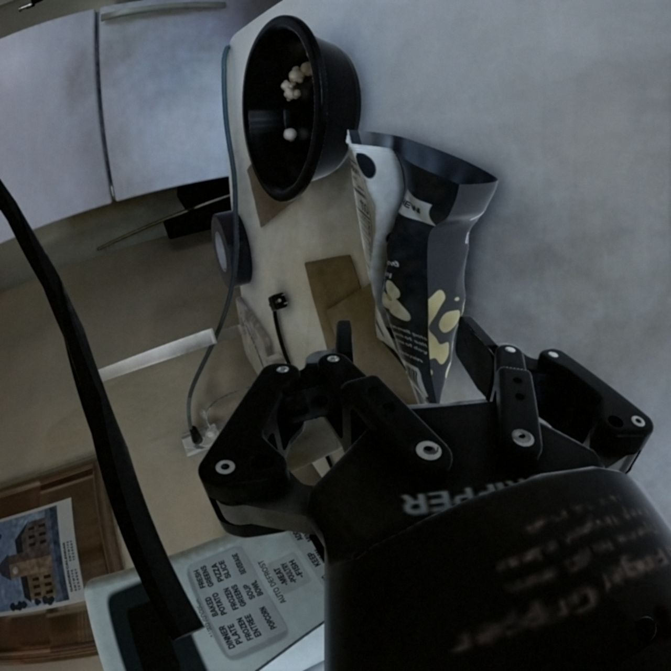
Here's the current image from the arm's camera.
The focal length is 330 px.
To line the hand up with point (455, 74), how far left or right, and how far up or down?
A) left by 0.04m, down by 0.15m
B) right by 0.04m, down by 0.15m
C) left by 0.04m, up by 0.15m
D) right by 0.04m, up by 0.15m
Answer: D
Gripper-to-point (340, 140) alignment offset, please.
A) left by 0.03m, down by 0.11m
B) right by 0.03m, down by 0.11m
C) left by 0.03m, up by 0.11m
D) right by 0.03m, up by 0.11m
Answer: C
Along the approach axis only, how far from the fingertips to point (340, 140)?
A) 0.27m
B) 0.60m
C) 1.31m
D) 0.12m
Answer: D
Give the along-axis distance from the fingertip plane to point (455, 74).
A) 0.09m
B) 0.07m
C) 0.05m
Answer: C
